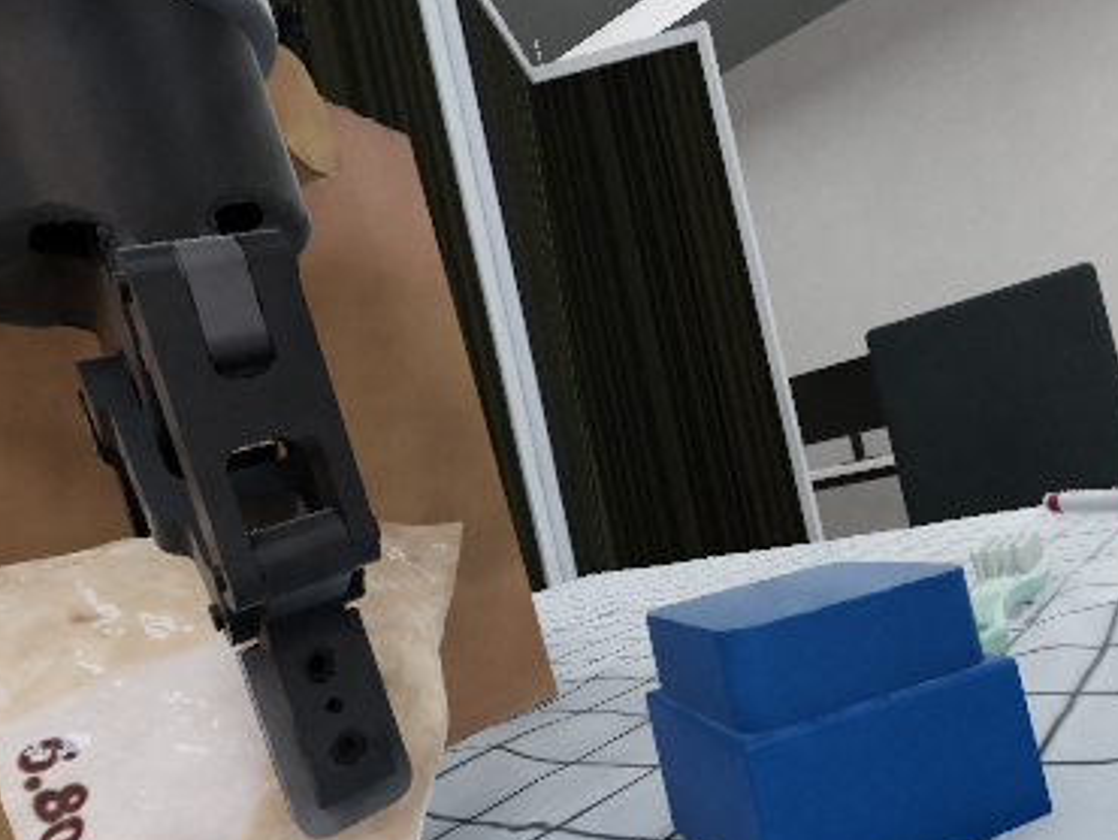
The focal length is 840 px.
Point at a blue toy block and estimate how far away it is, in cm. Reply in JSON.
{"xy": [856, 702], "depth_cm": 16.2}
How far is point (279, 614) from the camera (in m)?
0.14
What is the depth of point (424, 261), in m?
0.41
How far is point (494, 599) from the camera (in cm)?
38.5
